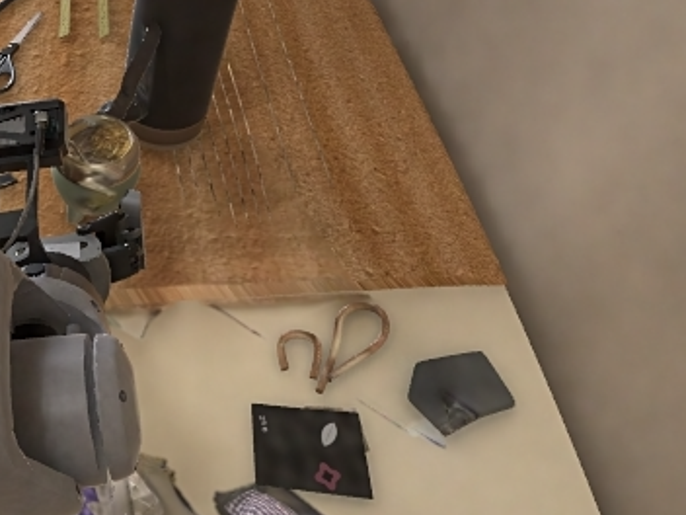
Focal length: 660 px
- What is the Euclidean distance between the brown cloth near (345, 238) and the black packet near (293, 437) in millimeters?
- 229 millimeters
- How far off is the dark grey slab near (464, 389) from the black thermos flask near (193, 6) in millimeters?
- 432 millimeters
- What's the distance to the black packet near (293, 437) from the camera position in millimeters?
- 541 millimeters
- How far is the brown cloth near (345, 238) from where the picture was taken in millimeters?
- 688 millimeters
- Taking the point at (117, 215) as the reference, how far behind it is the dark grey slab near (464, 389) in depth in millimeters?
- 160 millimeters
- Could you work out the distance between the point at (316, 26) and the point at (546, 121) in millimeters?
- 374 millimeters
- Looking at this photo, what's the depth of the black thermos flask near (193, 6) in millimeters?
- 544 millimeters
